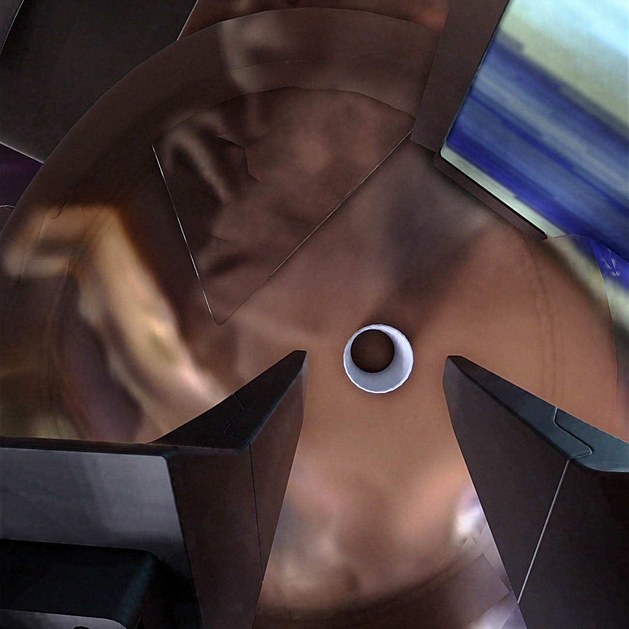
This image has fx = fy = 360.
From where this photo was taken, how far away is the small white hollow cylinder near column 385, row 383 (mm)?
Looks like 117 millimetres.
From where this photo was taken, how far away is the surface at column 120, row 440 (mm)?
Looks like 138 millimetres.
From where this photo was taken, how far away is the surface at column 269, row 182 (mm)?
Looks like 123 millimetres.
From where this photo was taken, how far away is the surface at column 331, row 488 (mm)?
Looks like 130 millimetres.
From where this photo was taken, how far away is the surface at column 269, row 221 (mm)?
Looks like 124 millimetres.
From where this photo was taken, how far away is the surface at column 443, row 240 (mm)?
Looks like 127 millimetres.
